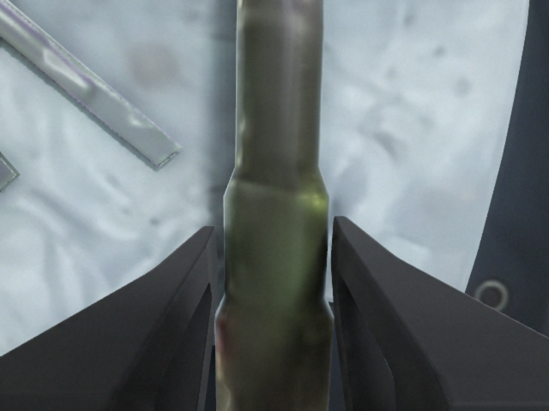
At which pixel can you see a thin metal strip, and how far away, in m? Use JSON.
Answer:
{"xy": [87, 87], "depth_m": 0.152}

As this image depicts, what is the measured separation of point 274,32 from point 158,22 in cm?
4.9

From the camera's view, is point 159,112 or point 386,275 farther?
point 159,112

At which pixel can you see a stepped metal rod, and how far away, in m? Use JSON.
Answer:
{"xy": [263, 294], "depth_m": 0.123}

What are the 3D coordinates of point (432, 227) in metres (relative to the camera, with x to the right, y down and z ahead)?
(0.047, 0.007, 0.163)

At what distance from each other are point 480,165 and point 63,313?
133 millimetres

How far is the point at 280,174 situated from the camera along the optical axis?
0.400 ft

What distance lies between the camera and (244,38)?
12.3 cm

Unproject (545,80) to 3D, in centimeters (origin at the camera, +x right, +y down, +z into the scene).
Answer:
(8.0, -3.7, 16.2)

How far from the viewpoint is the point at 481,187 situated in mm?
162

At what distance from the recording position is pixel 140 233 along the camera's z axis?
16.2 cm

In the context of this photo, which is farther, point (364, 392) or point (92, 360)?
point (364, 392)

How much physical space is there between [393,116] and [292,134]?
4.8 centimetres

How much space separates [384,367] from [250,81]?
0.224 ft

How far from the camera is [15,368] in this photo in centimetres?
6.4

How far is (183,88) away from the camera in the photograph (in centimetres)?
15.6

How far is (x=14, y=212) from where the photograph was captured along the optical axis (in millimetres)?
161

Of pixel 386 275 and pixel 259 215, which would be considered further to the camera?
pixel 259 215

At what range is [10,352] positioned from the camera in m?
0.068
